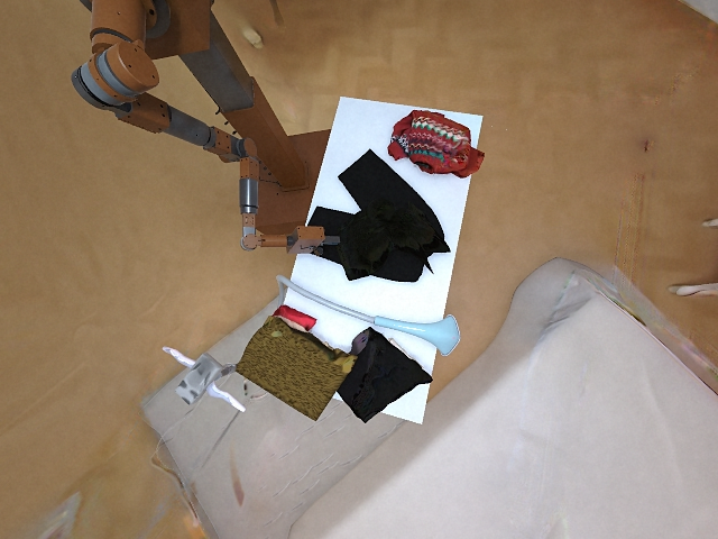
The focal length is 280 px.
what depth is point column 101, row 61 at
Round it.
0.50 metres
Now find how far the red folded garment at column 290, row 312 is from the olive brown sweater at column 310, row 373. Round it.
0.25 metres
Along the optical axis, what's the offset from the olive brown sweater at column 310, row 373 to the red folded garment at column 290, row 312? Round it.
0.15 metres
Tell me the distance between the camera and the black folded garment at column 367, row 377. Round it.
0.91 metres
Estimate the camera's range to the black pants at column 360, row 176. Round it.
1.12 metres
